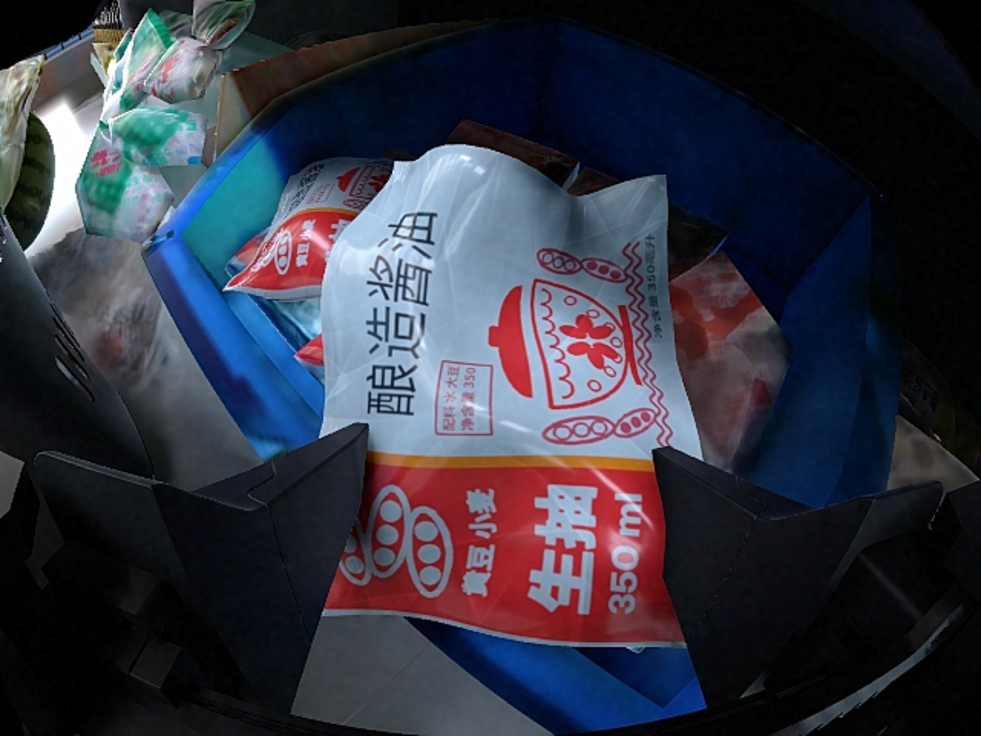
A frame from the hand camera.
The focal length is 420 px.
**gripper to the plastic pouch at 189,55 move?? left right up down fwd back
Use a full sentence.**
For the jaws to reach the plastic pouch at 189,55, they need to travel 19.2 cm left, 19.4 cm up and 13.0 cm forward.

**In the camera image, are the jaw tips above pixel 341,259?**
No.

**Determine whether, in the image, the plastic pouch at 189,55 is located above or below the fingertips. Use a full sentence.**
The plastic pouch at 189,55 appears above the fingertips in the image.

